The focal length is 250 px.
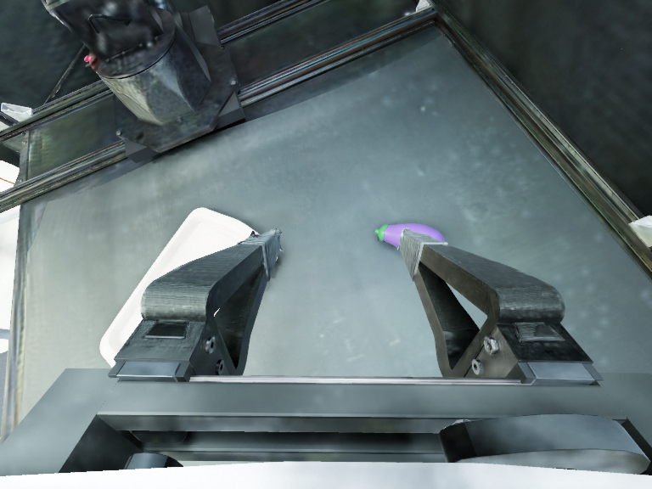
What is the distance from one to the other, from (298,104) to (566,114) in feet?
1.135

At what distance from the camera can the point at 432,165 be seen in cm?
32.9

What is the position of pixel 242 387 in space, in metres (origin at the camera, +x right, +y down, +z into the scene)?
(-0.020, 0.035, 0.062)

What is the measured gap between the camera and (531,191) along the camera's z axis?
29.9cm

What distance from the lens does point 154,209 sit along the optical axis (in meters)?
0.378

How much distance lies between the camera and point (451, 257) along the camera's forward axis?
102 mm

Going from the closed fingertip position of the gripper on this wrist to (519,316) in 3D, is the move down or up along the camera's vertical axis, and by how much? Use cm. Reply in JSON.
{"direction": "down", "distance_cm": 2.7}

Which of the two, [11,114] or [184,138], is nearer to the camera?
[184,138]

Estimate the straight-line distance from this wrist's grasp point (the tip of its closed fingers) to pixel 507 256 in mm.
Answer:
231

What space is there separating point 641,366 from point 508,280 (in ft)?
0.971

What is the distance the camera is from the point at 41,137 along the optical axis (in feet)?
1.555

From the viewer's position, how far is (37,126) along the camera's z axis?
1.579 feet

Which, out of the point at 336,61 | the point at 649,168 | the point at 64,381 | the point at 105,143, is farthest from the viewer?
the point at 105,143

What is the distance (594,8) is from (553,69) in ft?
0.201

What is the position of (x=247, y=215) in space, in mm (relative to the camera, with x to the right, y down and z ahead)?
(-108, -40, 350)

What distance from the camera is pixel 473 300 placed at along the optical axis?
8.6 cm

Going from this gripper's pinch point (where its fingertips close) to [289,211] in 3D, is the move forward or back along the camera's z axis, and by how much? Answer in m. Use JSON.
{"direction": "forward", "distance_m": 0.189}

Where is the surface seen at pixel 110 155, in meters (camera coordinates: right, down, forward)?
(-0.344, -0.142, 0.406)

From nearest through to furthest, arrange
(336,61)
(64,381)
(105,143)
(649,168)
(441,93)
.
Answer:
1. (64,381)
2. (649,168)
3. (441,93)
4. (336,61)
5. (105,143)

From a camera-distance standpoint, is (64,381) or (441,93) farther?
(441,93)

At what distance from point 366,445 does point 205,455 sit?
0.152 feet

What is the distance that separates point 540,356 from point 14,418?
1.765ft

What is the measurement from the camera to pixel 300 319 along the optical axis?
29.5 centimetres

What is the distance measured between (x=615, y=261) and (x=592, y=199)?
0.070m

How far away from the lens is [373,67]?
1.305 feet

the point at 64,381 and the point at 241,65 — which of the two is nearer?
the point at 64,381

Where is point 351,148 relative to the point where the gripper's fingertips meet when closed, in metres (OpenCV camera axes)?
(0.026, -0.128, 0.204)
